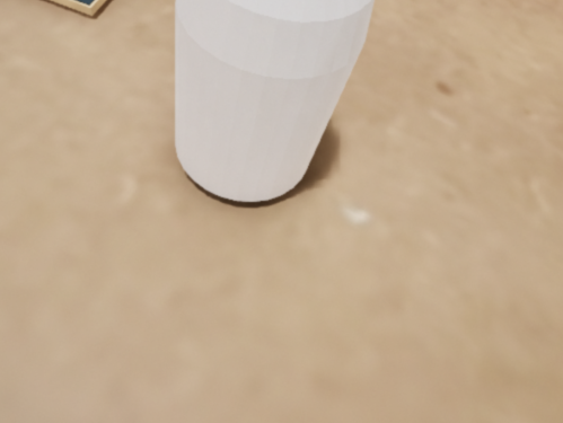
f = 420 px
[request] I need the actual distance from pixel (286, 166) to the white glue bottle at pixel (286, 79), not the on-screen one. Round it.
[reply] 0.03 metres
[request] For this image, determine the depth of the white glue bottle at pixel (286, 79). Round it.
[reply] 0.08 metres
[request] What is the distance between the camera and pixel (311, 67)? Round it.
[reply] 0.08 metres
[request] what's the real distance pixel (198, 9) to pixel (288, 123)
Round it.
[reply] 0.03 metres
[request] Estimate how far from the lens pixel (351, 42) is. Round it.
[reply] 0.08 metres
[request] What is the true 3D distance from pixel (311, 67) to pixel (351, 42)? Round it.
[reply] 0.01 metres
